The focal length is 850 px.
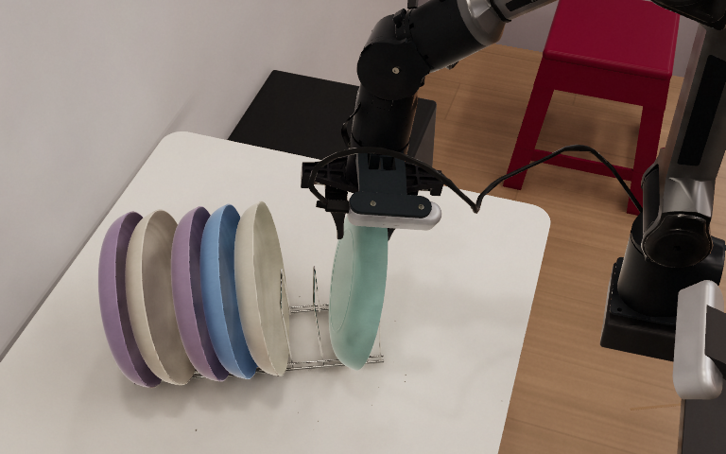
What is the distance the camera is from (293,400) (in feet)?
3.225

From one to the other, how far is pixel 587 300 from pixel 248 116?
0.953 metres

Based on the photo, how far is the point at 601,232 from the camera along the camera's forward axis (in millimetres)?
2175

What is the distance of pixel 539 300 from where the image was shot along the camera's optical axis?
202.6cm

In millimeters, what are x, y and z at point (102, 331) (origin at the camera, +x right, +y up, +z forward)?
(-324, -130, 1053)

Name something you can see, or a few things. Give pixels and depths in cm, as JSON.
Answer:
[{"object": "green plate", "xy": [363, 266], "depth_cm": 88.5}]

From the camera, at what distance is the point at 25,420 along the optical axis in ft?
3.178

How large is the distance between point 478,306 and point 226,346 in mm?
349

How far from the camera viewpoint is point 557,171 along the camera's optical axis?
2330 mm

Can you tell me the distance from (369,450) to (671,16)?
1578 mm

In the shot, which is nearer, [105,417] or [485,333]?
[105,417]

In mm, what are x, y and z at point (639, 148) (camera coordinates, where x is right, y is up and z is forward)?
(683, 193, 2088)

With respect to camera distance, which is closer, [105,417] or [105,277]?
[105,277]

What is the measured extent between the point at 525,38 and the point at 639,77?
778 mm

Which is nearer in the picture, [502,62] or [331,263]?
[331,263]

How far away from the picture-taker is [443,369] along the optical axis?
1.010 m

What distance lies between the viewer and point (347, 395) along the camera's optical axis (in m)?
0.987

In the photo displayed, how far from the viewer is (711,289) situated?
21.31 inches
